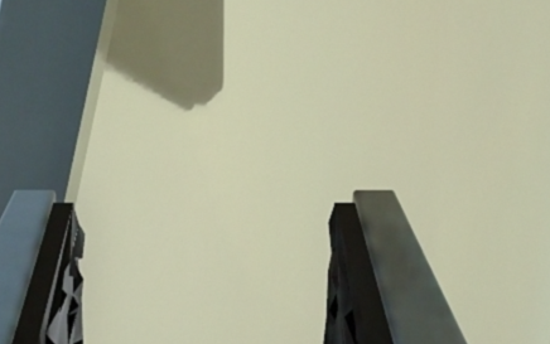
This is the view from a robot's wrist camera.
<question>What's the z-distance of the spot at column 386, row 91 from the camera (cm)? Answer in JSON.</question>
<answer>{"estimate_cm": 20.5}</answer>
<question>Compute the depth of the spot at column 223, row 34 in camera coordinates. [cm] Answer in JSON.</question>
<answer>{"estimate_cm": 16.1}</answer>
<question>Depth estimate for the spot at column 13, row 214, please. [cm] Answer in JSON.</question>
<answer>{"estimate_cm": 11.2}</answer>
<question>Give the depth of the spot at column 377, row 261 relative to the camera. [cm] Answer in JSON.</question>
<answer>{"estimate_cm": 10.6}</answer>
